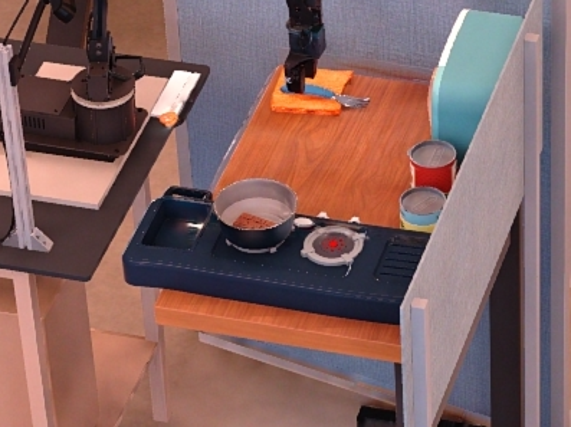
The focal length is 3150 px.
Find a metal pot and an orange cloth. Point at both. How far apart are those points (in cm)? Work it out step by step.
Metal pot: pixel (268, 194), depth: about 443.0 cm
Orange cloth: pixel (295, 107), depth: about 469.7 cm
Offset in the image plane: about 14.6 cm
Depth offset = 469.7 - 443.0 = 26.7 cm
Distance = sqrt(offset in the image plane^2 + depth offset^2) = sqrt(14.6^2 + 26.7^2) = 30.4 cm
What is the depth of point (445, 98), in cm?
446.5
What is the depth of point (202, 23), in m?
5.005
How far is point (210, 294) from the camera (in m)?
4.378
